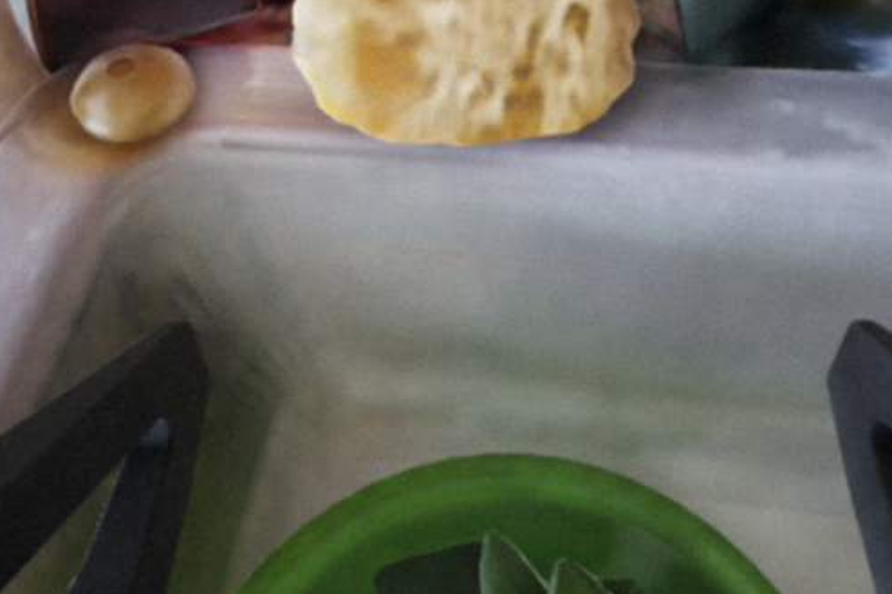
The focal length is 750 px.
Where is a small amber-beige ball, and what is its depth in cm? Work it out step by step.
Pixel: (152, 102)
Endpoints: (73, 111), (191, 72)
Size in pixels = sqrt((191 - 73)**2 + (111 - 72)**2) = 124 px
Real size ~ 3.3 cm
Distance from the camera = focal length * real size / size in pixels = 750 * 3.3 / 124 = 20.0 cm
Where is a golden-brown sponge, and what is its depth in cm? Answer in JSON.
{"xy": [519, 22], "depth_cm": 16.2}
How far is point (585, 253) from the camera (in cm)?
22.2
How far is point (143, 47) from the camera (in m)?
0.21
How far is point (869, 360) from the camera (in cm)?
10.7
